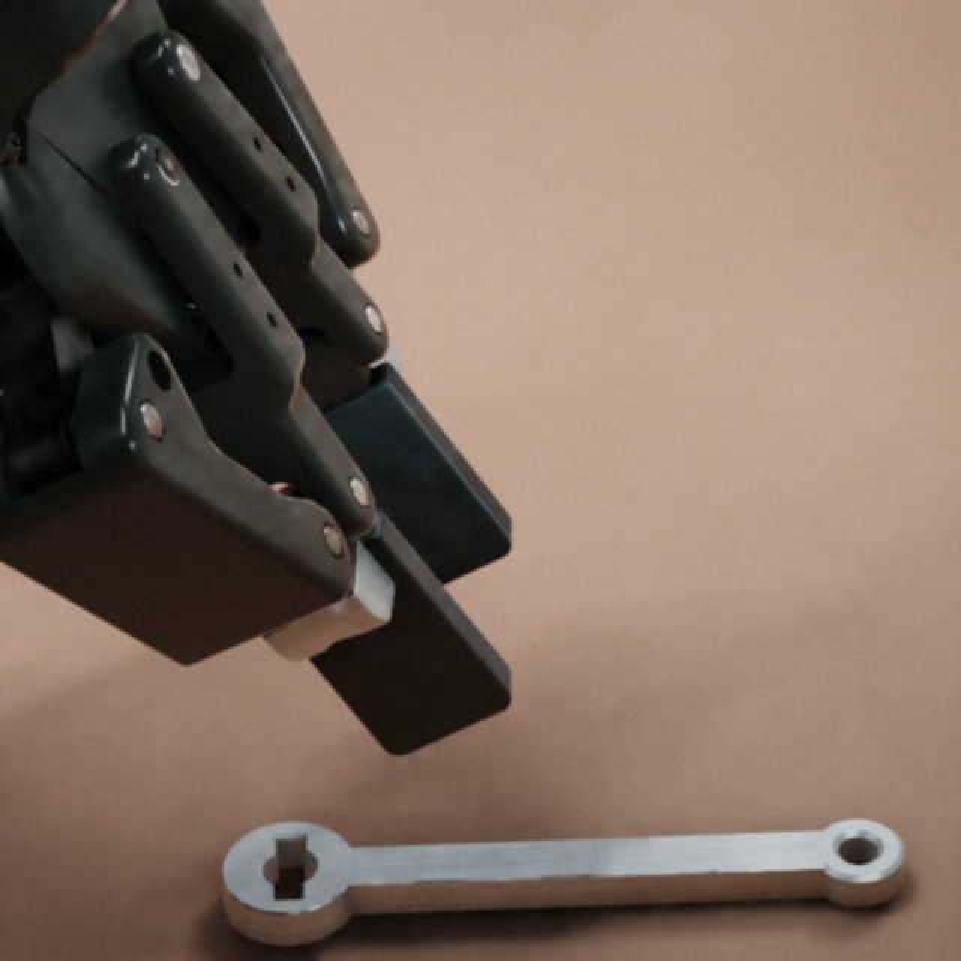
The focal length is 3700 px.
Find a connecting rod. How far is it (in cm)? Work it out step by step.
Location: (413, 879)
Edge pixels: (222, 884), (902, 881)
Size in the image = sqrt((902 - 222)^2 + (884 - 881)^2) = 680 px
Real size: about 11.0 cm
Depth = focal length * real size / size in the image = 3700 * 11.0 / 680 = 59.9 cm
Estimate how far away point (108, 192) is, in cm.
49.4
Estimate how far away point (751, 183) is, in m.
0.776
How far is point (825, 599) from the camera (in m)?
0.666
